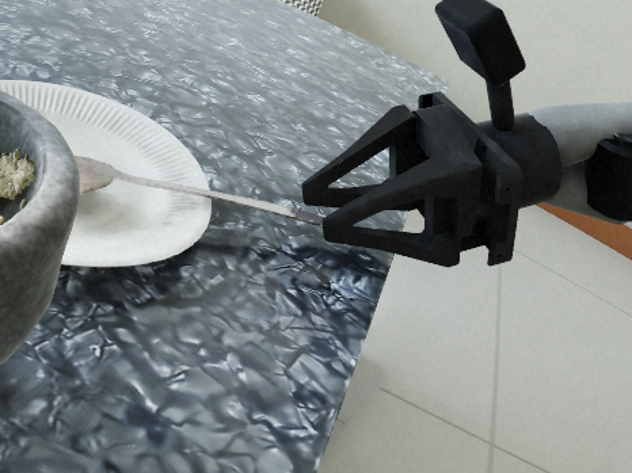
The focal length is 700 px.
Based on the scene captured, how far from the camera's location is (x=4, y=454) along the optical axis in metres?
0.206

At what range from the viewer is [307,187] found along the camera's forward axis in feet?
1.325

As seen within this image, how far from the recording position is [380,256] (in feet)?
1.403

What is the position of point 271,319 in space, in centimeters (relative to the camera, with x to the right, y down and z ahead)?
(-2.1, 3.9, 33.0)

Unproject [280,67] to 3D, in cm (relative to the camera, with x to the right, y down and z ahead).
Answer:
(-3.4, -16.6, 67.6)

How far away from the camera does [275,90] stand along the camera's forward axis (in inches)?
24.08

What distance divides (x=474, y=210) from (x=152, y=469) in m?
0.225

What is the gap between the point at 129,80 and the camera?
19.83 inches

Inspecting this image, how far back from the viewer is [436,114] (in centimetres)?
40.4

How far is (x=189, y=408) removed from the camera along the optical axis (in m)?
0.260

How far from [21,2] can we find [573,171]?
1.567ft

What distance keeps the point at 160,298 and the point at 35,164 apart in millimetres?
129

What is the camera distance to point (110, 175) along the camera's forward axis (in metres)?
0.340
